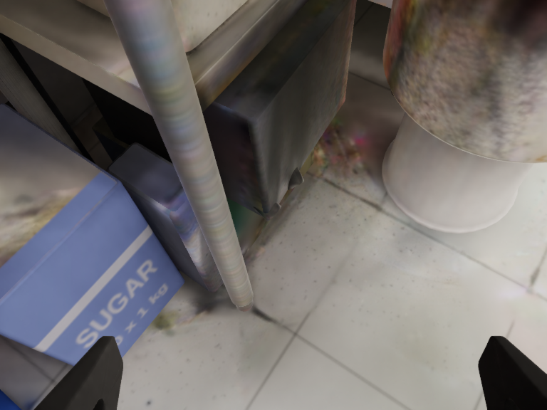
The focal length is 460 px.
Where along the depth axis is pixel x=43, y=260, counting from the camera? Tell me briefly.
Looks like 519 mm.
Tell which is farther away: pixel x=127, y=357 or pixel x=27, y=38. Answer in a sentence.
It's pixel x=127, y=357.
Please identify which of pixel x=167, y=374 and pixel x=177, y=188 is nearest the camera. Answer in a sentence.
The nearer one is pixel x=177, y=188.
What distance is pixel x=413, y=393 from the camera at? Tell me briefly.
754 mm or so.
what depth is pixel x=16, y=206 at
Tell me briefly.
Depth: 555 mm.
